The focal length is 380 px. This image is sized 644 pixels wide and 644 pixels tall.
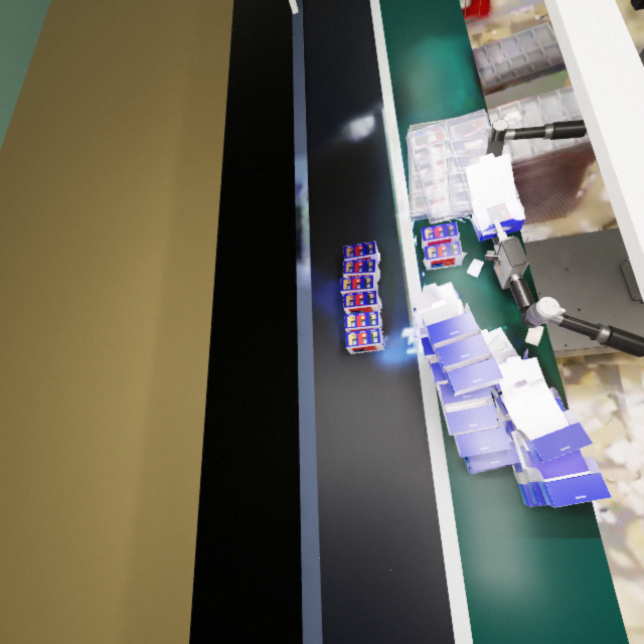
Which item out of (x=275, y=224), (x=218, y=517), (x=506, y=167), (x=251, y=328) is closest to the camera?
(x=506, y=167)

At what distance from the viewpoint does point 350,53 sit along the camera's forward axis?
1.922m

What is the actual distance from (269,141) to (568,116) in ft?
4.401

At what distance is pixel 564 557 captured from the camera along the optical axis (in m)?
1.031

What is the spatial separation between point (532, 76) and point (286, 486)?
237.8cm

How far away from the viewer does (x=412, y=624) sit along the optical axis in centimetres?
107.5

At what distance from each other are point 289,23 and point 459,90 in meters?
1.132

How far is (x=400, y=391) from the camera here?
1.298 m

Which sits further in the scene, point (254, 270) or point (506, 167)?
point (254, 270)

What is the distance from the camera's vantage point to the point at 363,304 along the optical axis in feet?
4.467

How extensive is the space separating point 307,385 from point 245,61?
1.882 metres

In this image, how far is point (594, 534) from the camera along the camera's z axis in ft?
3.378

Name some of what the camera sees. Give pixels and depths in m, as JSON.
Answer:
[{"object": "empty box", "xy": [567, 481], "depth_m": 0.905}]

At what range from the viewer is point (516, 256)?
101.7 centimetres

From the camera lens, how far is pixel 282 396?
1403 millimetres

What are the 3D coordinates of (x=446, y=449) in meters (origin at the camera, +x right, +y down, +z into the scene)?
(0.392, 0.401, 1.197)

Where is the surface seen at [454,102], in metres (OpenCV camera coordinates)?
(0.572, -0.950, 1.641)

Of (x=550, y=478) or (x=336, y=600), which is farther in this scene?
(x=336, y=600)
